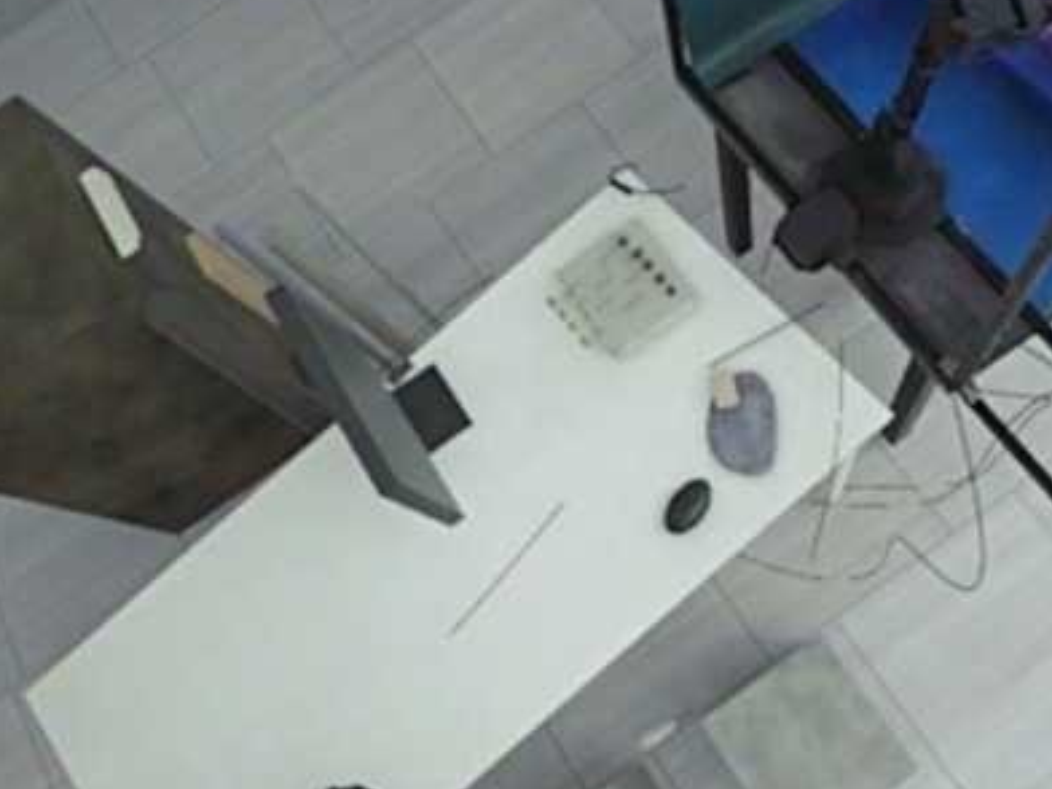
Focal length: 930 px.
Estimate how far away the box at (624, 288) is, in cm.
159.8
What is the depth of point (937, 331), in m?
1.49
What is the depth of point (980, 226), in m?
1.52
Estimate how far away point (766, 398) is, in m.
1.51
